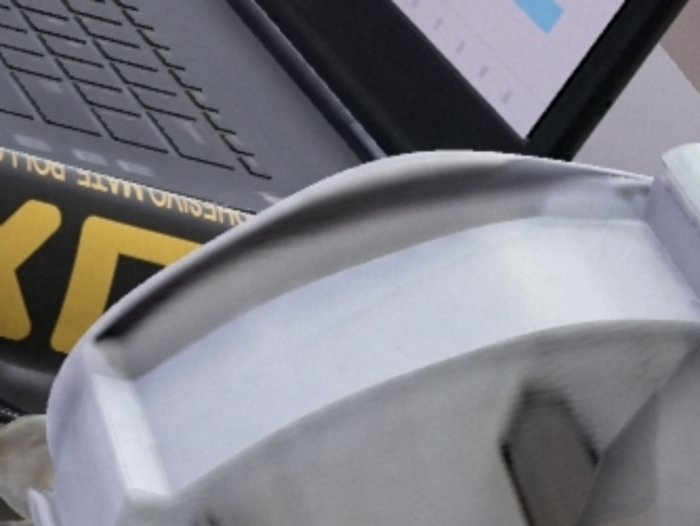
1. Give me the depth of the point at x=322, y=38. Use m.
Roughly 1.39 m
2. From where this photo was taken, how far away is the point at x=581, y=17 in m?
Roughly 1.28 m
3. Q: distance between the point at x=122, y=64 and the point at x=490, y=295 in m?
Roughly 0.40 m
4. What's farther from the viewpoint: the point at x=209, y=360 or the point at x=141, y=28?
The point at x=141, y=28
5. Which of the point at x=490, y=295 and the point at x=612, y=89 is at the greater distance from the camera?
The point at x=612, y=89
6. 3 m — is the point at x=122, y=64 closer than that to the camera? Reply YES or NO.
YES
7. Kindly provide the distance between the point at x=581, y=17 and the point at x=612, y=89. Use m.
Roughly 0.04 m
